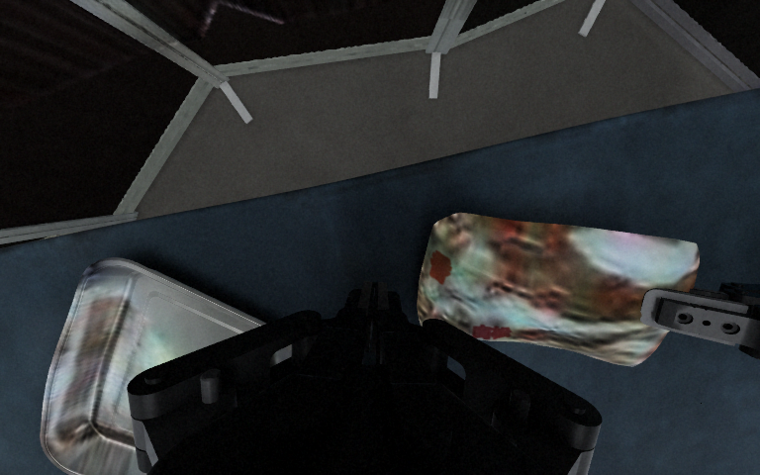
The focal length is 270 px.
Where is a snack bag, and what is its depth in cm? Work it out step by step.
Location: (510, 274)
Edges: (548, 346), (565, 224)
Apparent span = √((565 − 548)² + (346 − 224)²) = 123 px
Actual span ≈ 7.8 cm
Depth = focal length × actual span / apparent span = 270 × 7.8 / 123 = 17.1 cm
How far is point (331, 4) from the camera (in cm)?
56.6
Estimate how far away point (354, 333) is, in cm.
9.0
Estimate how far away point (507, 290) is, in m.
0.166
